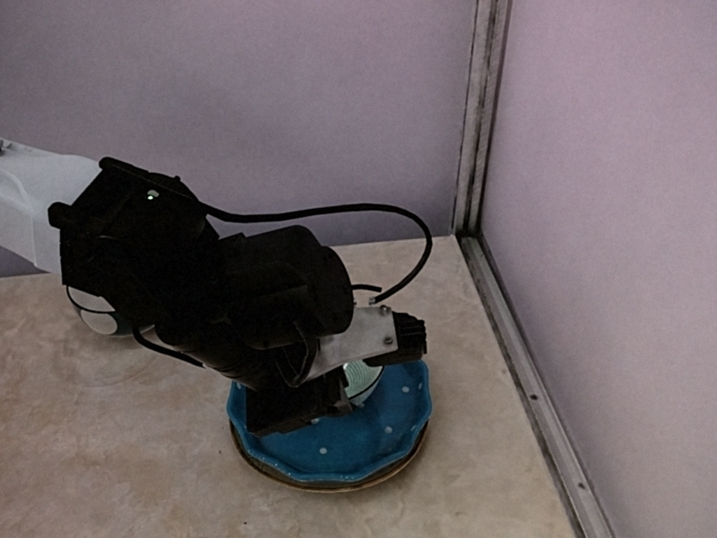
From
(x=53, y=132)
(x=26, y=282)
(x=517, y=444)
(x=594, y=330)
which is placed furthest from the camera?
(x=26, y=282)

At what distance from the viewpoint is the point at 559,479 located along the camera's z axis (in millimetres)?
645

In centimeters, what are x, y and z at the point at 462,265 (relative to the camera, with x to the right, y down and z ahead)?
(13.2, -0.4, 84.1)

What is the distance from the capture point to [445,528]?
1.909ft

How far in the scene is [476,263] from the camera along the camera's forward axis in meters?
0.870

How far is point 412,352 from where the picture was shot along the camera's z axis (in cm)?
49.3

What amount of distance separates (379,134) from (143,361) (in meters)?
0.393

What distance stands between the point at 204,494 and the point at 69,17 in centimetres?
50.1

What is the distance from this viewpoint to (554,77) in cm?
63.0

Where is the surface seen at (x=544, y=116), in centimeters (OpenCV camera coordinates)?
(18.6, -15.2, 66.2)

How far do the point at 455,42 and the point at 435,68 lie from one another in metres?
0.037

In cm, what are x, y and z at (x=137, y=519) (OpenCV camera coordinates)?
(-19.6, 22.3, 59.0)

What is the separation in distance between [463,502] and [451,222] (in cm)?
43.5

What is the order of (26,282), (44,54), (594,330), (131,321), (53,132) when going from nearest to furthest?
(131,321)
(594,330)
(44,54)
(53,132)
(26,282)

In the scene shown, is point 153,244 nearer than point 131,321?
Yes

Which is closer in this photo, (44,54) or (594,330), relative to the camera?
(594,330)

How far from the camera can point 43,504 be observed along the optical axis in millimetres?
601

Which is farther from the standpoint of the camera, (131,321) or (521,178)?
(521,178)

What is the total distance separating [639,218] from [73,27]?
0.589m

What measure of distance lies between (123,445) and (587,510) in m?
0.445

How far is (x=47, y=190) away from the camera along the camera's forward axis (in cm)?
38.4

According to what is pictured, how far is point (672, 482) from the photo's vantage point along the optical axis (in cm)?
49.5

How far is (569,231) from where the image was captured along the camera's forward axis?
2.070ft
